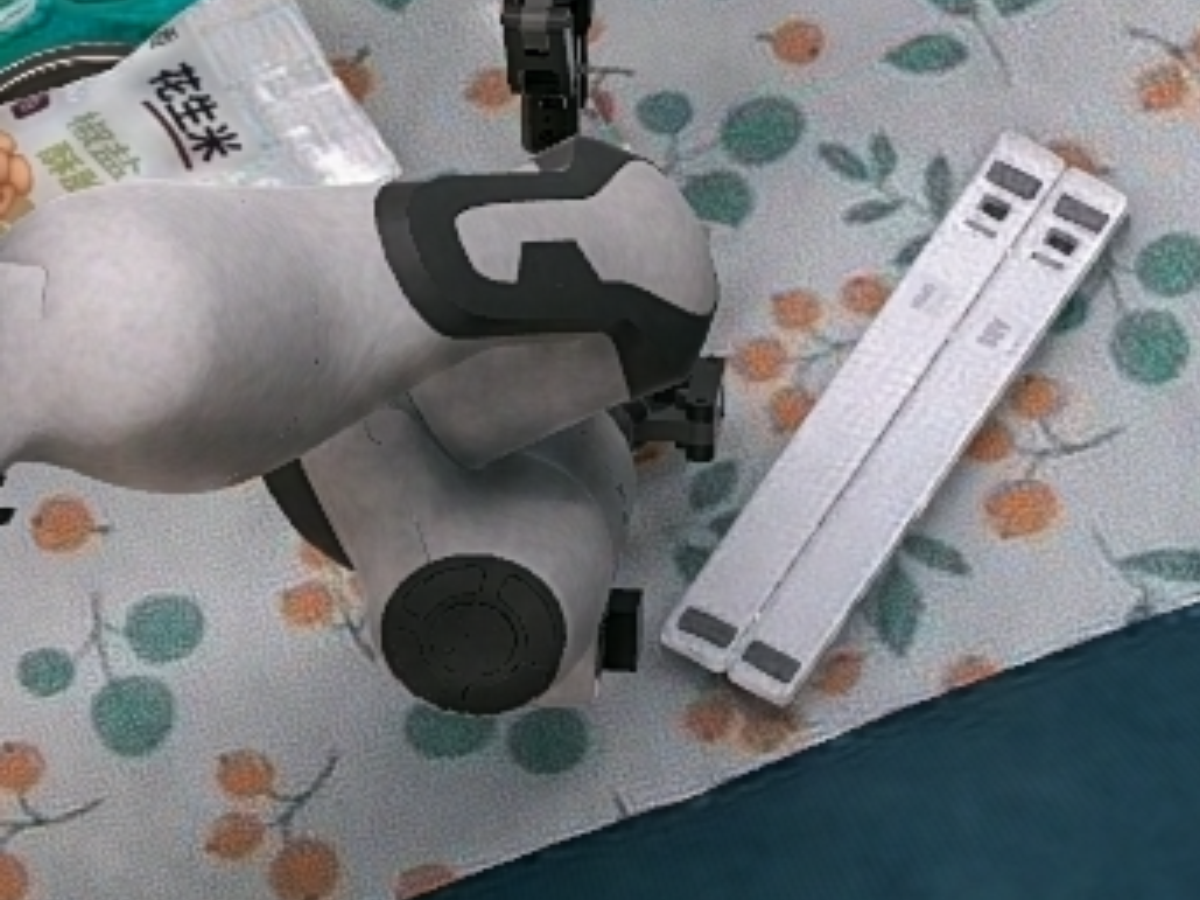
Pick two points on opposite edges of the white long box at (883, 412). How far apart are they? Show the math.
Physical size ≈ 6.2 cm
Edge pixels: (834, 378), (955, 461)
Size in the image = √((955 - 834)² + (461 - 378)²) = 147 px
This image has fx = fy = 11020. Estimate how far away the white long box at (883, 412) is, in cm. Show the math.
Depth = focal length · physical size / size in the image = 11020 · 6.2 / 147 = 464.8 cm
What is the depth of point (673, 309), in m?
4.105
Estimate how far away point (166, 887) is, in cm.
432.0
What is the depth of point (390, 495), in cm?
410.1
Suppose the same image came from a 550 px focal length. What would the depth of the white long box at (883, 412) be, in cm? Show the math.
Depth = focal length · physical size / size in the image = 550 · 6.2 / 147 = 23.2 cm
